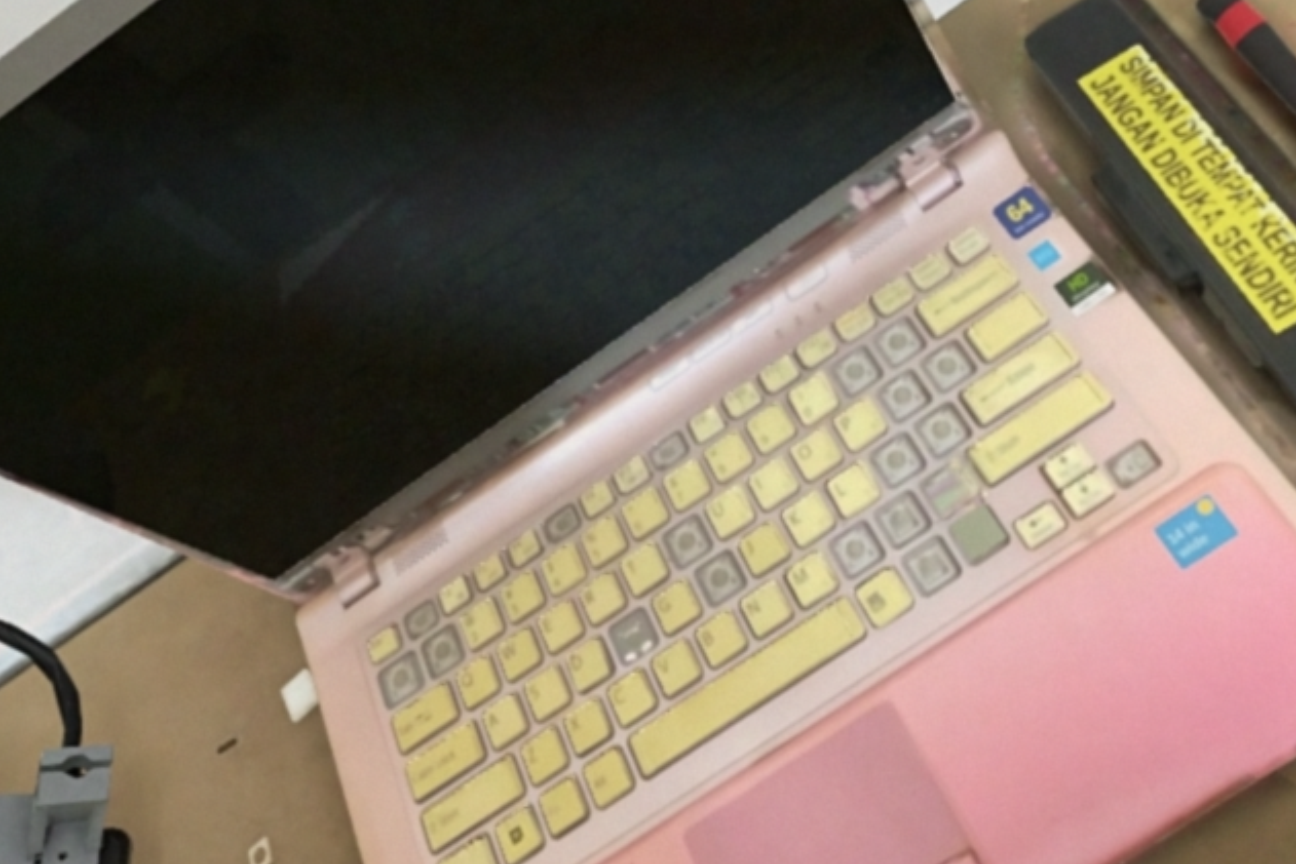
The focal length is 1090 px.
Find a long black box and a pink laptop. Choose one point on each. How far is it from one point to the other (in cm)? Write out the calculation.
Long black box: pixel (1182, 171), depth ≈ 39.2 cm
Pink laptop: pixel (559, 497), depth ≈ 42.5 cm
Offset across the image ≈ 26.2 cm
Depth offset = 42.5 − 39.2 = 3.3 cm
Total distance = √(offset across the image² + depth offset²) = √(26.2² + 3.3²) = 26.4 cm
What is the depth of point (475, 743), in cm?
39.6
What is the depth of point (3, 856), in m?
0.34
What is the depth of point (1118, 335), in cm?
37.4
